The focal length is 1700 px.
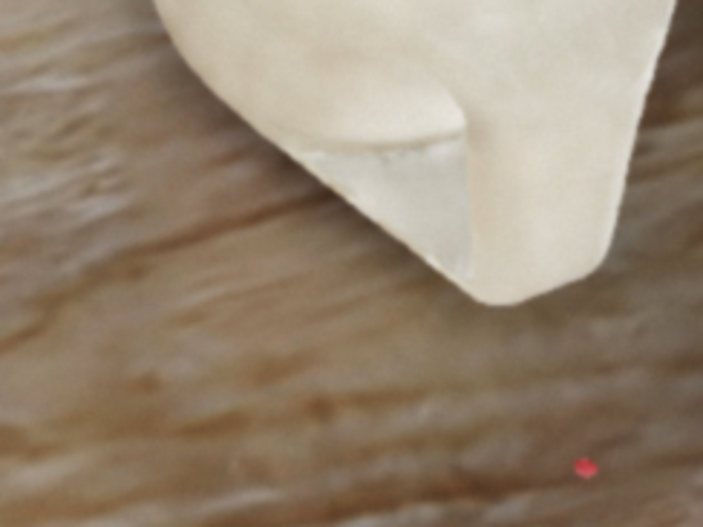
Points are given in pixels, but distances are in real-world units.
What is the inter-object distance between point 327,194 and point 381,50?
0.318 ft

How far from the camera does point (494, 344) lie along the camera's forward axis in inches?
12.06

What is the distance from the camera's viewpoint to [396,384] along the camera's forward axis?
0.304m

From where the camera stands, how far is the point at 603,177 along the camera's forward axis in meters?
0.239

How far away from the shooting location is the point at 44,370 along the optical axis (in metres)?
0.299

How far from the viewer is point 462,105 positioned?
0.698 feet

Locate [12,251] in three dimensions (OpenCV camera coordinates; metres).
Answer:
(-0.059, -0.002, 0.300)

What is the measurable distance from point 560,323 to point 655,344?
18mm

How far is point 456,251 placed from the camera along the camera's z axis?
0.916ft

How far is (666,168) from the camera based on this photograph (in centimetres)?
31.1

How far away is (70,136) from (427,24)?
0.113 m

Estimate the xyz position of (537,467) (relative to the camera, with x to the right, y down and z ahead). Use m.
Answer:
(0.033, 0.037, 0.306)

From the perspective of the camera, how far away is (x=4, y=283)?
299mm

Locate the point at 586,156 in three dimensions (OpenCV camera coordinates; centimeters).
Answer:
(3.2, -1.4, 23.0)

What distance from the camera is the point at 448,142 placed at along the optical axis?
0.961 ft

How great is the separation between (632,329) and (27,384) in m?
0.109
